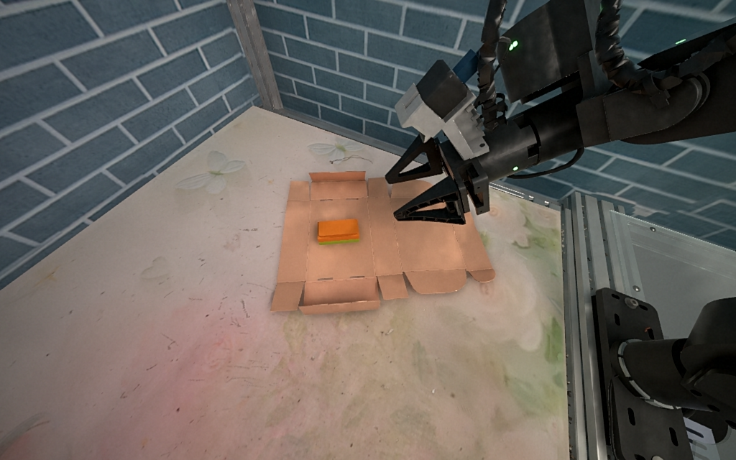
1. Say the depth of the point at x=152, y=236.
33.2 cm.
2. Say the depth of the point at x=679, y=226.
41.2 cm.
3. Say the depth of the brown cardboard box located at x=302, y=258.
32.5 cm.
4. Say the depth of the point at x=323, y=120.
56.3 cm.
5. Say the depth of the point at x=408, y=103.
18.5 cm.
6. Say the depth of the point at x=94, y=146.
31.5 cm.
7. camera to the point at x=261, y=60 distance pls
47.6 cm.
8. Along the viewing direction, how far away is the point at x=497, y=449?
23.0 cm.
